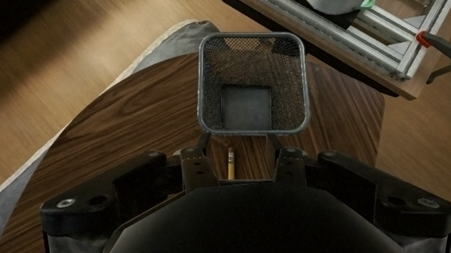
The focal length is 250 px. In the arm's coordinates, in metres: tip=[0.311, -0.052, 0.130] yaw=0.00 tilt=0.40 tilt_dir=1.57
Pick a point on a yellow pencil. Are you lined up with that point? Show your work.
Yellow pencil: at (231, 153)
Spot straight below the gripper: (235, 153)
Error right in the image ≈ -0.005 m
Error up in the image ≈ 0.000 m
Image right, in the arm's axes = (cos(yaw), sin(yaw)) = (cos(0.00), sin(0.00)) = (1.000, 0.000)
Image up, in the arm's axes = (-sin(yaw), cos(yaw)) = (0.000, 1.000)
Move = error right × image right + error up × image up = -0.005 × (1.000, 0.000) + 0.000 × (0.000, 1.000) = (-0.005, 0.000) m
Target = tip + move = (0.311, -0.052) + (-0.005, 0.000) = (0.306, -0.052) m
Length of the move = √((-0.005)² + 0.000²) = 0.005 m
Lined up (within 0.02 m)? 0.005 < 0.02, so yes
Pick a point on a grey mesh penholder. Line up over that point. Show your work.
Grey mesh penholder: at (247, 105)
Spot straight below the gripper: (235, 153)
Error right in the image ≈ 0.016 m
Error up in the image ≈ 0.063 m
Image right, in the arm's axes = (cos(yaw), sin(yaw)) = (cos(0.00), sin(0.00)) = (1.000, 0.000)
Image up, in the arm's axes = (-sin(yaw), cos(yaw)) = (0.000, 1.000)
Move = error right × image right + error up × image up = 0.016 × (1.000, 0.000) + 0.063 × (0.000, 1.000) = (0.016, 0.063) m
Target = tip + move = (0.311, -0.052) + (0.016, 0.063) = (0.327, 0.011) m
Length of the move = √(0.016² + 0.063²) = 0.065 m
Lined up to begin with (within 0.02 m)? 0.065 ≥ 0.02, so no
